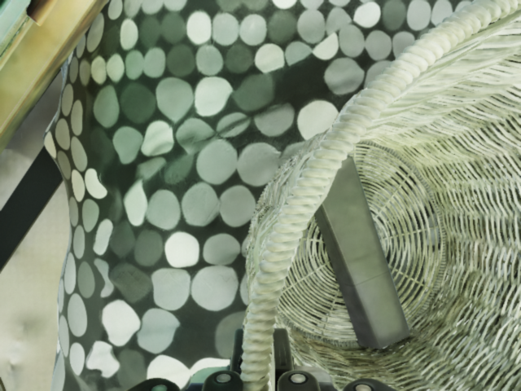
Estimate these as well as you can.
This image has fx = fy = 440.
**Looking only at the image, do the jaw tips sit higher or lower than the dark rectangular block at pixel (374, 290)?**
lower

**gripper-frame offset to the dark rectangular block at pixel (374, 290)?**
right by 10.0 cm / down by 4.3 cm / forward by 20.8 cm

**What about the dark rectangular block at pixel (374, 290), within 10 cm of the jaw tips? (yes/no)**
no

